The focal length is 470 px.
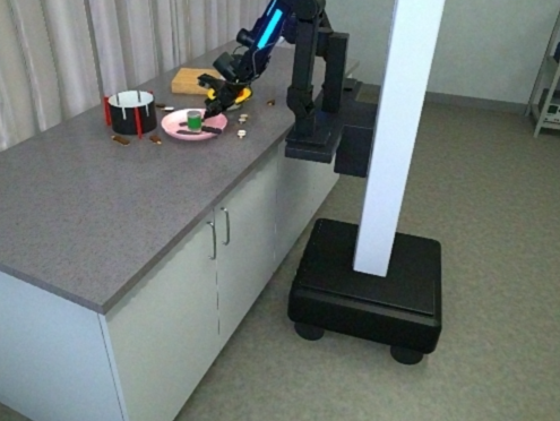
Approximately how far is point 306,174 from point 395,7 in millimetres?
944

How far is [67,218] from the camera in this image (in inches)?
48.02

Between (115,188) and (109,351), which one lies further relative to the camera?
(115,188)

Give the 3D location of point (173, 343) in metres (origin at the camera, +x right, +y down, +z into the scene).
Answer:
(-0.309, 0.385, 1.394)

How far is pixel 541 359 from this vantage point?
1914mm

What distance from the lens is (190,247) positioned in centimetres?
132.8

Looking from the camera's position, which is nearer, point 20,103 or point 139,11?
point 20,103

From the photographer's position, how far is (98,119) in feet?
5.632

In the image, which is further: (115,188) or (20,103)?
(20,103)

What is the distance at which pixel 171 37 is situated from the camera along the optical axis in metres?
2.176

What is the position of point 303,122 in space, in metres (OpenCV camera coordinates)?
(0.070, -0.260, 1.396)

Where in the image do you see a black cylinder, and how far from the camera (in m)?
[121, 119], 1.572 m

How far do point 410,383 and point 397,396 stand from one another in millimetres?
82

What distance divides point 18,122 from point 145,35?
2.308 feet

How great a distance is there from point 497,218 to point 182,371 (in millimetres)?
1994

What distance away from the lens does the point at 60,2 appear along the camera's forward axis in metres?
1.577

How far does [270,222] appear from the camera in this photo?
6.228ft

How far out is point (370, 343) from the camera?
6.374ft
